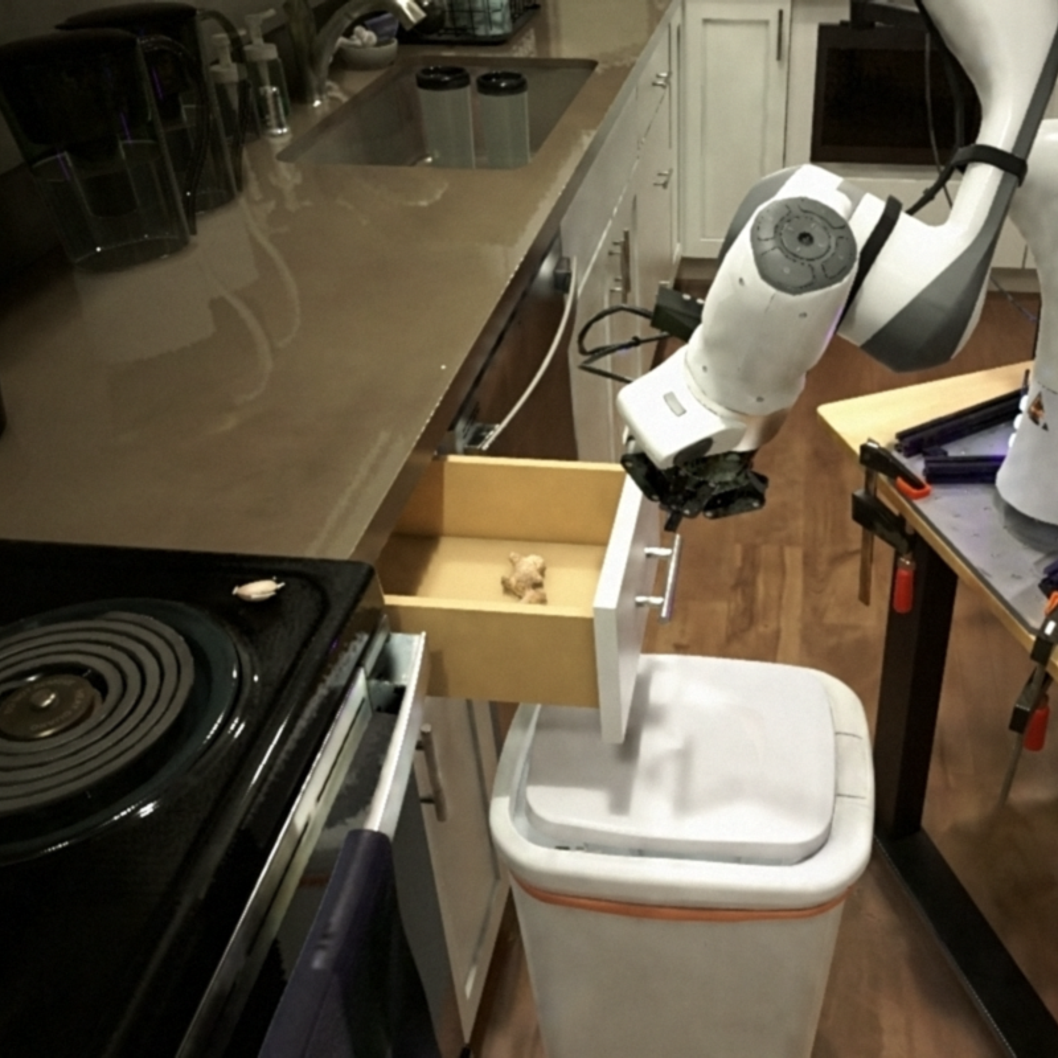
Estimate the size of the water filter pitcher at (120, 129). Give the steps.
Physical size ~ 24.1 cm
Edges: (31, 178), (206, 82)
Size in the image = sqrt((206 - 31)**2 + (178 - 82)**2) = 200 px
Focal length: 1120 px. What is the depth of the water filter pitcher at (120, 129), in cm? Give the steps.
Distance from the camera = focal length * physical size / size in the image = 1120 * 24.1 / 200 = 135.0 cm
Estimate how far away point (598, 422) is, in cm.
216.5
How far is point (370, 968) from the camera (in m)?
0.729
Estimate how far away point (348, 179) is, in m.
1.684
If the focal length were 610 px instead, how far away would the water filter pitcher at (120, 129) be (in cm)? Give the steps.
Distance from the camera = focal length * physical size / size in the image = 610 * 24.1 / 200 = 73.5 cm
